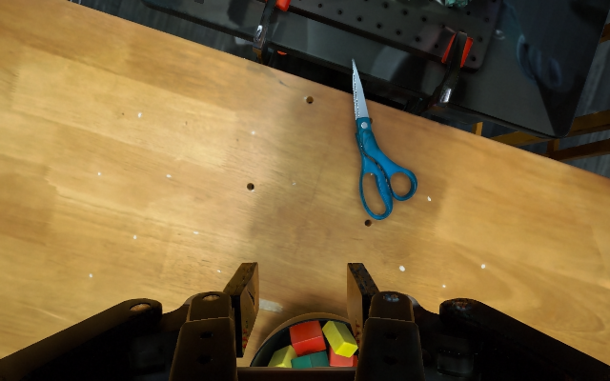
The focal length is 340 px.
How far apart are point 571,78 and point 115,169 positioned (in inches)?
23.82

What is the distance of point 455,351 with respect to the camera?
8.9cm

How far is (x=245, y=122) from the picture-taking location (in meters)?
0.424

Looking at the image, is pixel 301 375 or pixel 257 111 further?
pixel 257 111

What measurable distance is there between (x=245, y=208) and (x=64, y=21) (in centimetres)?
31.4

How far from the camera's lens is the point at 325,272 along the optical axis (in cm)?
44.1

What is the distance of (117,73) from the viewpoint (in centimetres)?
41.3

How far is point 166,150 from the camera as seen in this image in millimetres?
421

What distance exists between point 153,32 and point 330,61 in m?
0.221

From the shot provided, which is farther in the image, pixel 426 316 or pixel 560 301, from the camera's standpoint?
pixel 560 301

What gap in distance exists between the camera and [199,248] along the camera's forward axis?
1.413ft

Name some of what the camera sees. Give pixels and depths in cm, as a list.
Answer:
- blue scissors [371,145]: 42.5 cm

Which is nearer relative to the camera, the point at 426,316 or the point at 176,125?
the point at 426,316

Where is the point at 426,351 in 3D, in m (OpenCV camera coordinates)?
(0.035, 0.046, 0.096)

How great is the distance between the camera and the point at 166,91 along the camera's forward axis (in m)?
0.417

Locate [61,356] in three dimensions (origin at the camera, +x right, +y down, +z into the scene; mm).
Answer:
(-51, 35, 71)

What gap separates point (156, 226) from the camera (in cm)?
42.6

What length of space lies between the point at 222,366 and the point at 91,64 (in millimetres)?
468
